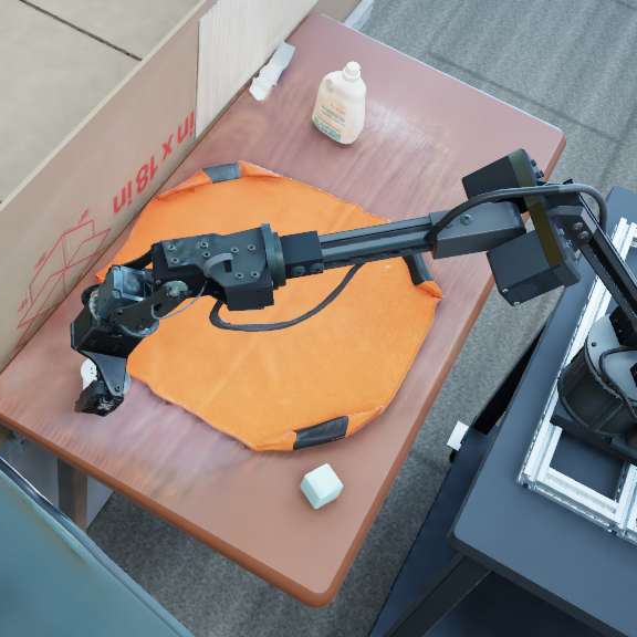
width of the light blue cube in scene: 3.2cm
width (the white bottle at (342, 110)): 5.5cm
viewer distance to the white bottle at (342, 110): 104.8cm
